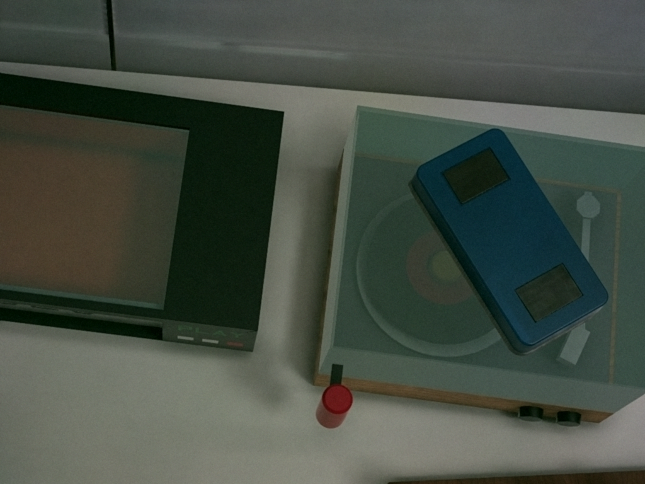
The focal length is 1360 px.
1. Tell me if the surface at (465, 92) is farther away than the blue whiteboard eraser located at (488, 249).
yes
2. Estimate how far from the lens the surface at (552, 263) is.
69.2 cm
3. Is the surface at (180, 57) farther from the camera than the surface at (48, 300), or is it the other way around?
the surface at (180, 57)
4. what is distance of the black box located at (104, 172) to the camera
75.8 cm
